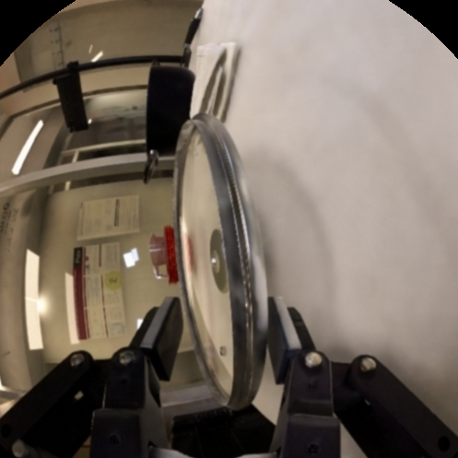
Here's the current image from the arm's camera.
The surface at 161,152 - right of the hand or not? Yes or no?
no
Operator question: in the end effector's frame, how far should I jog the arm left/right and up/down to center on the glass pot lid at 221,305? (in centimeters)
left by 0.5 cm, down by 4.5 cm
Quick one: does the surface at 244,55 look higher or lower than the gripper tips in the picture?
higher
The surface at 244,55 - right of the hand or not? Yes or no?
yes
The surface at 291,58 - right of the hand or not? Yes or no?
yes
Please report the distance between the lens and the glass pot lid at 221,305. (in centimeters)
roughly 18.0 cm
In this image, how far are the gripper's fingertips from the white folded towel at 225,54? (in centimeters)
roughly 26.5 cm
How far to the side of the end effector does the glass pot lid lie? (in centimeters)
left by 0.5 cm
